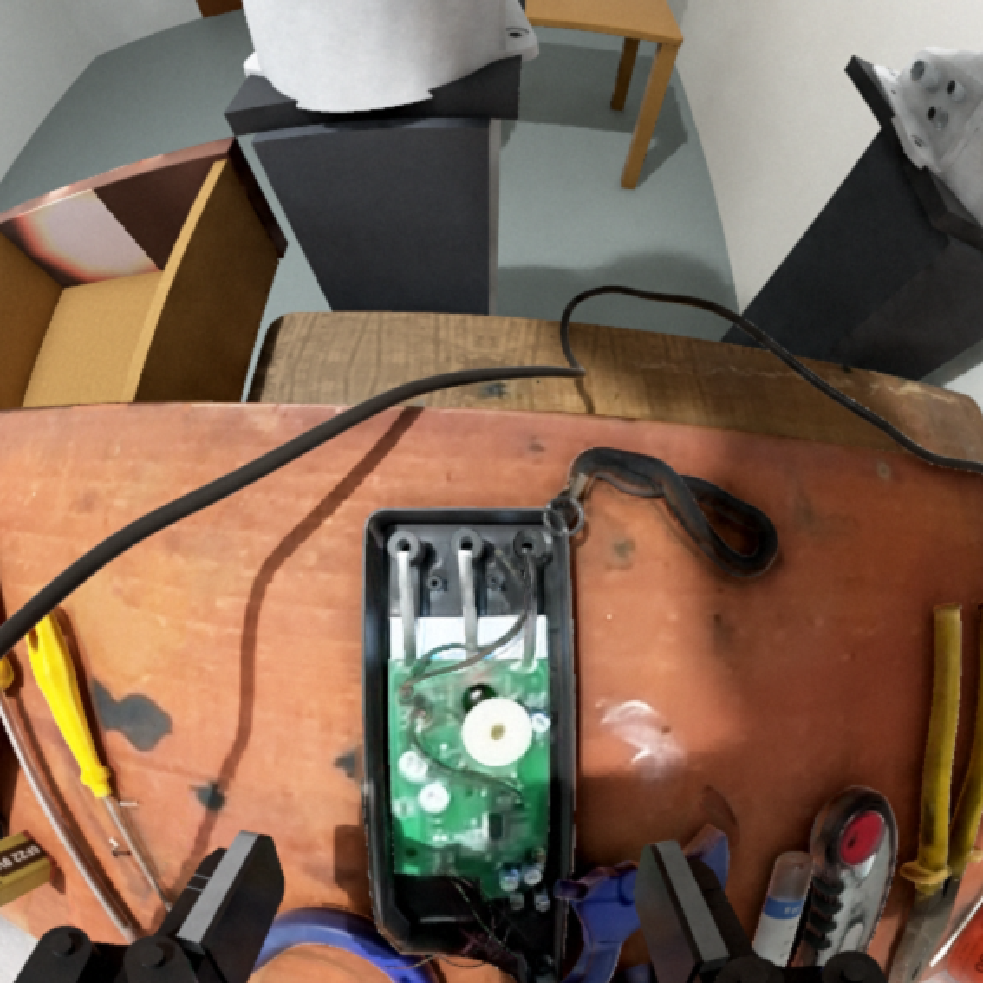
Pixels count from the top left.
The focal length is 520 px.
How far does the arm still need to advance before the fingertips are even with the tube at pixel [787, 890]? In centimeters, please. Approximately 2.6 cm.
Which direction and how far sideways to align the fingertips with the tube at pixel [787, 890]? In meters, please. 0.124 m to the right.
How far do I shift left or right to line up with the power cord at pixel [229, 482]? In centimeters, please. 6.5 cm to the left.
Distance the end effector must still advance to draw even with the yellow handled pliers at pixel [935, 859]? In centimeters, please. Approximately 1.8 cm.
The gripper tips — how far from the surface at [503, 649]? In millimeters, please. Approximately 74 mm.
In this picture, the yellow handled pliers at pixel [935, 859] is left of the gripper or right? Right.
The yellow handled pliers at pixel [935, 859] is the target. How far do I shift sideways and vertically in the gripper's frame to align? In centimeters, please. 21.1 cm to the right, 8.1 cm down.
